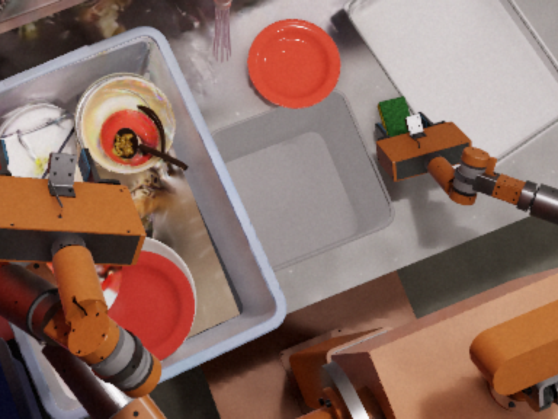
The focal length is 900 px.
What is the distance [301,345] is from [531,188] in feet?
3.088

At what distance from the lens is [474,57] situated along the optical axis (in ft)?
6.319

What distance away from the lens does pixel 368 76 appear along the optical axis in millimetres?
1862

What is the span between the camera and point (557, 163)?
187.0cm

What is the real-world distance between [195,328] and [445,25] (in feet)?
2.785

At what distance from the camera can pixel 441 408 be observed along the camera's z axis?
3.033 ft

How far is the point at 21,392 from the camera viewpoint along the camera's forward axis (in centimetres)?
149.4

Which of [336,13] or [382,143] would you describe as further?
[336,13]

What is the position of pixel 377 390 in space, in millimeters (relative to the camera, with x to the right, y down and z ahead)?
(104, 192, 960)

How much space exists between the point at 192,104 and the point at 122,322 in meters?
0.380

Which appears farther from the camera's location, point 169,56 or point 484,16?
point 484,16

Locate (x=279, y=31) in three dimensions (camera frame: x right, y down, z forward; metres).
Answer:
(0.001, -0.363, 1.838)

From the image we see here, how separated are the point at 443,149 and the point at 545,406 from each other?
0.913 metres

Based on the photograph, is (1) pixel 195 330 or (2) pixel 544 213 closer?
(2) pixel 544 213

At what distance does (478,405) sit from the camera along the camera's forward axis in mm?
929

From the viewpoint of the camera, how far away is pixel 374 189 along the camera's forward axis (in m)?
1.879

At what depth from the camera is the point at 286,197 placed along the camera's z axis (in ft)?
6.661
